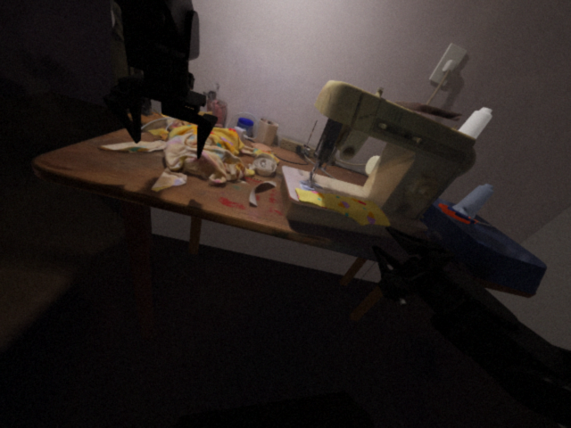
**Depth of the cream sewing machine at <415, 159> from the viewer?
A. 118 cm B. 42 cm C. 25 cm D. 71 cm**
B.

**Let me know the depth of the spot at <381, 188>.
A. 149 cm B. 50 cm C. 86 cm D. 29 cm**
B.

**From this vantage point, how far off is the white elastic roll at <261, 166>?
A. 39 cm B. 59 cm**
B.

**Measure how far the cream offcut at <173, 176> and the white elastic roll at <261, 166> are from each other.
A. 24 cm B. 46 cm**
A.

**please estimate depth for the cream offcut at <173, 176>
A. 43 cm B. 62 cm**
A.

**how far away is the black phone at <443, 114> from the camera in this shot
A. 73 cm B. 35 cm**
B.

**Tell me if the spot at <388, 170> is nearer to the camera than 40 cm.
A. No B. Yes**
A.

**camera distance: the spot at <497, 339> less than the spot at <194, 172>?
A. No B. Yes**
B.

